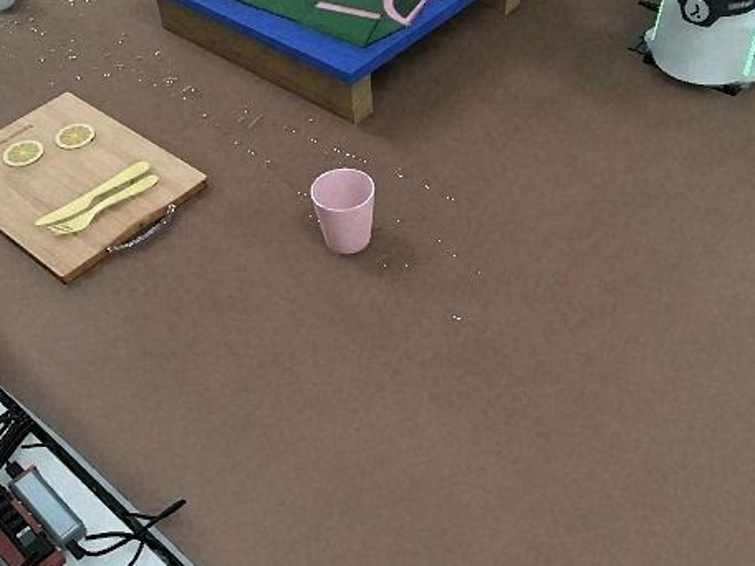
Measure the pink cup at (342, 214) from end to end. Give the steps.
True size ≈ 10.4 cm
Opposite edges: (342, 168), (342, 253)
Size in the image = 253 − 168 = 85 px
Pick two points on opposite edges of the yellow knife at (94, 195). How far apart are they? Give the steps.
True size ≈ 16.4 cm
Opposite edges: (43, 225), (149, 164)
Size in the image = √((149 − 43)² + (225 − 164)²) = 122 px
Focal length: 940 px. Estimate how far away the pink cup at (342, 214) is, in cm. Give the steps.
Depth = focal length × true size / size in the image = 940 × 10.4 / 85 = 115.0 cm
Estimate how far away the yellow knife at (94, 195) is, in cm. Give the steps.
Depth = focal length × true size / size in the image = 940 × 16.4 / 122 = 126.4 cm
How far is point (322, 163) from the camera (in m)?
1.30
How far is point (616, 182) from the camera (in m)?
1.23
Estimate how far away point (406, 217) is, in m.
1.21
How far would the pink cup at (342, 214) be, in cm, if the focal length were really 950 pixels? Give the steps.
Depth = focal length × true size / size in the image = 950 × 10.4 / 85 = 116.2 cm
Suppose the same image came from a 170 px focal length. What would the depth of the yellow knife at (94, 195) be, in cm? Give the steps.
Depth = focal length × true size / size in the image = 170 × 16.4 / 122 = 22.9 cm
